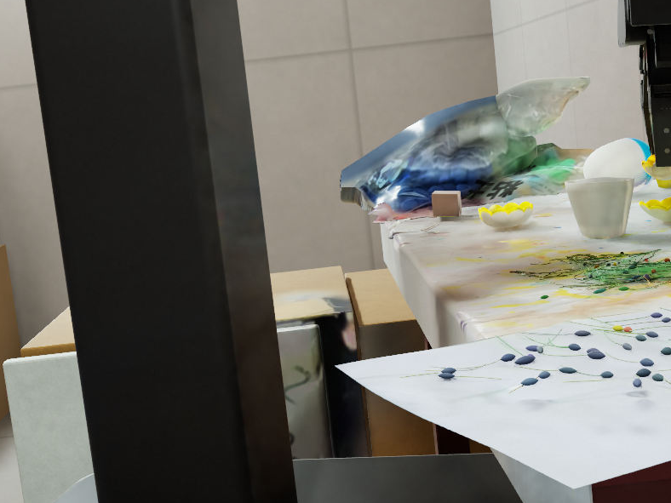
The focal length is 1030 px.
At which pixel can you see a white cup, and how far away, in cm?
(590,206), 91.3 cm

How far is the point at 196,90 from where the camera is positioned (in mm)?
840

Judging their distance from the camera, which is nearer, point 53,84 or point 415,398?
point 415,398

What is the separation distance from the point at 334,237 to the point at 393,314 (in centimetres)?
118.2

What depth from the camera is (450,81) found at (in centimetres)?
271.8

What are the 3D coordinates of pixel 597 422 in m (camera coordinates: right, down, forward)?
(0.100, 0.065, 0.397)

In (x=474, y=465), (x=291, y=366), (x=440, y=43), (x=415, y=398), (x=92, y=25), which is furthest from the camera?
(x=440, y=43)

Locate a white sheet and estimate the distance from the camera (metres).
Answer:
(524, 404), 0.437 metres

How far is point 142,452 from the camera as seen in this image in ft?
2.946

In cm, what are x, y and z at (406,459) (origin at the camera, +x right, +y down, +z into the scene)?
(8.3, 24.2, 120.8)

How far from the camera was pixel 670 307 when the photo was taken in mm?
603

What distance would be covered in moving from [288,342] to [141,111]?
28.14 inches

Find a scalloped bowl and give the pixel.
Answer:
(511, 210)

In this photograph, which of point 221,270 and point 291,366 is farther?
point 291,366

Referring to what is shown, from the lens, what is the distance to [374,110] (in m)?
2.722

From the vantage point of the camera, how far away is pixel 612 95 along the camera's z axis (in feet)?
5.717

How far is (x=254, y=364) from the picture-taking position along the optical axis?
0.930 meters

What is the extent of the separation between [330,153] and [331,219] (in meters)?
0.176

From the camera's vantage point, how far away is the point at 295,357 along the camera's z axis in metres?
1.514

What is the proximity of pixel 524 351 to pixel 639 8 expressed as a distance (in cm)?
35.0
